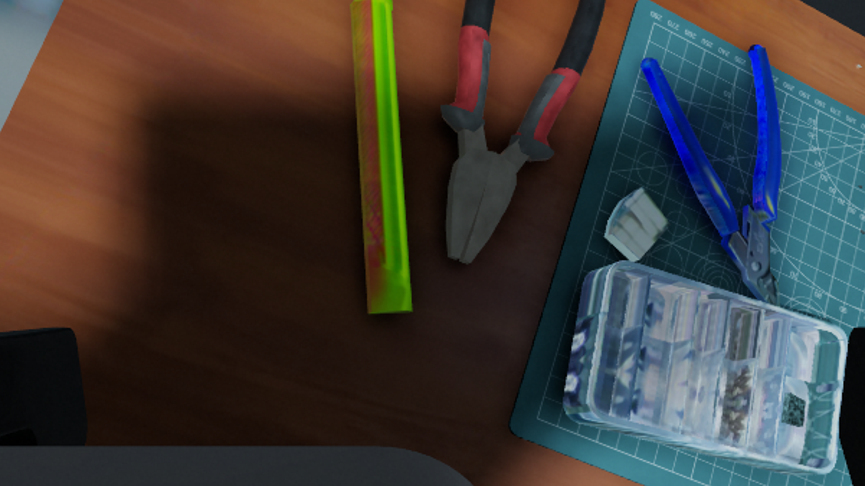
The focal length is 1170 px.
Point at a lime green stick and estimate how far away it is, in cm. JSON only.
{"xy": [379, 23], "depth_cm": 49.9}
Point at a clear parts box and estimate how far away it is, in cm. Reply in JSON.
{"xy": [690, 341], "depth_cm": 51.5}
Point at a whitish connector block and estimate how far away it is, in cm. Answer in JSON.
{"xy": [629, 213], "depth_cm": 52.9}
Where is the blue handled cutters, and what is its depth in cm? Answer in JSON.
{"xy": [757, 271], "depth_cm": 55.3}
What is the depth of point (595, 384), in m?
0.488
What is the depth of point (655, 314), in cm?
52.9
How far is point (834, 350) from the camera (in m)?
0.547
